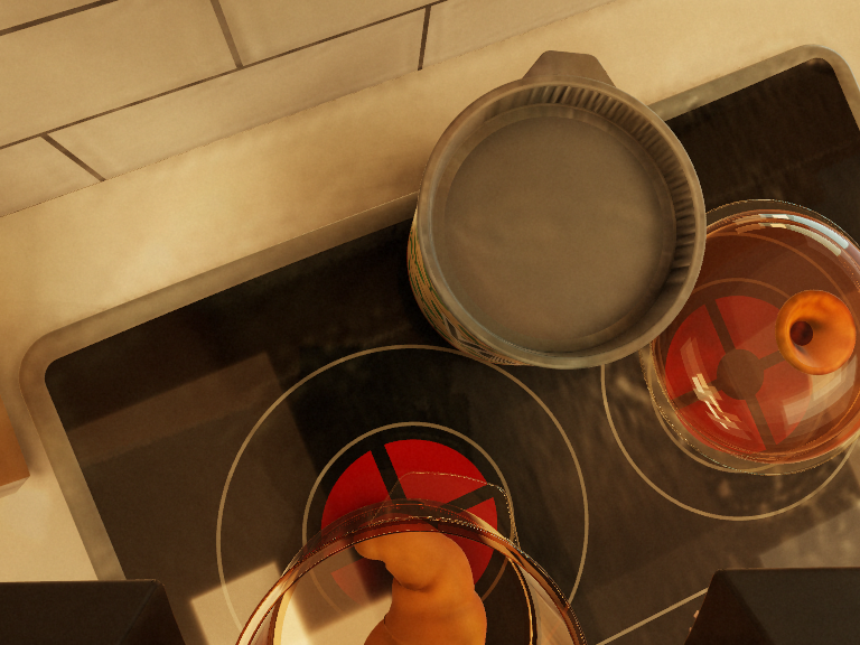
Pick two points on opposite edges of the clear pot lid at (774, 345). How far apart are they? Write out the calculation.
True size ≈ 8.3 cm
Edge pixels: (717, 462), (834, 224)
Size in the image = √((834 − 717)² + (462 − 224)²) = 265 px
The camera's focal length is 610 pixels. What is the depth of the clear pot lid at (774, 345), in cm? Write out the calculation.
Distance = focal length × true size / size in the image = 610 × 8.3 / 265 = 19.1 cm
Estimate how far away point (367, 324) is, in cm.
18.2
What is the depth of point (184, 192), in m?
0.182
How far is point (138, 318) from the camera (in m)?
0.174
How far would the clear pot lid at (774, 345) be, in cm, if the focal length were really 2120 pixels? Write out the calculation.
Distance = focal length × true size / size in the image = 2120 × 8.3 / 265 = 66.4 cm
